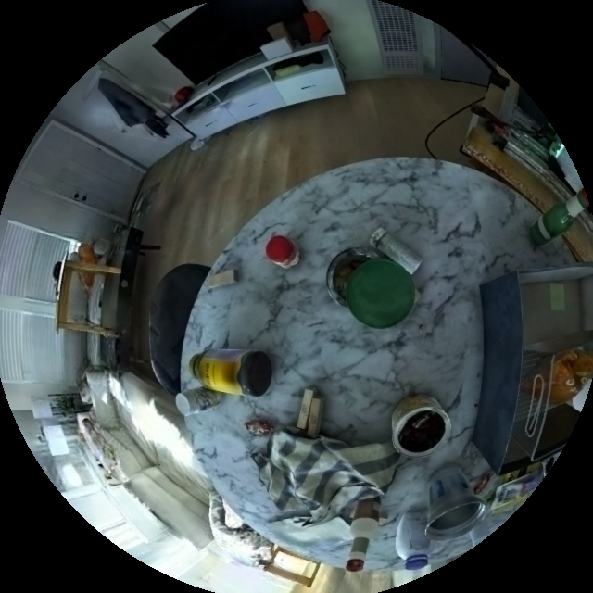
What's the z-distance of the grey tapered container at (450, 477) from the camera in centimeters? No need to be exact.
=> 18 centimeters
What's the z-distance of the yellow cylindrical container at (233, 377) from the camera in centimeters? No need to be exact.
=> 31 centimeters
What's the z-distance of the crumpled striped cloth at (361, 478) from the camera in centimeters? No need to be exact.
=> 23 centimeters
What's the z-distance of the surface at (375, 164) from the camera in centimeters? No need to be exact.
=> 35 centimeters
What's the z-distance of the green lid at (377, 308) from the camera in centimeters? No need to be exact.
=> 25 centimeters
